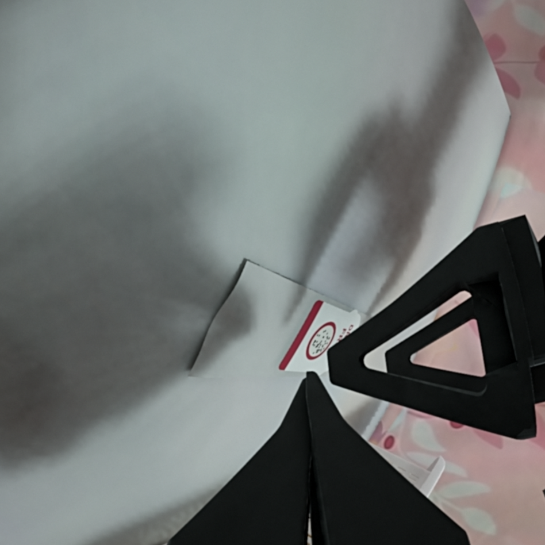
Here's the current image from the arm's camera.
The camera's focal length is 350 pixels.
<question>Estimate depth: the point at (223, 200).
[A] 43.9 cm
[B] 4.7 cm
[C] 20.9 cm
[D] 9.9 cm</question>
<answer>D</answer>
<question>Estimate depth: the point at (202, 107).
[A] 8.0 cm
[B] 4.2 cm</question>
<answer>A</answer>
<question>Estimate depth: the point at (490, 387).
[A] 3.9 cm
[B] 1.8 cm
[C] 17.2 cm
[D] 8.2 cm</question>
<answer>D</answer>
<question>Estimate depth: the point at (532, 37).
[A] 25.1 cm
[B] 41.3 cm</question>
<answer>A</answer>
<question>Estimate depth: the point at (76, 509).
[A] 10.4 cm
[B] 17.5 cm</question>
<answer>A</answer>
<question>Estimate depth: the point at (360, 297).
[A] 40.6 cm
[B] 19.6 cm</question>
<answer>B</answer>
<question>Check whether the distance from the camera to the point at (22, 457) exceeds 20 cm.
[A] Yes
[B] No</question>
<answer>B</answer>
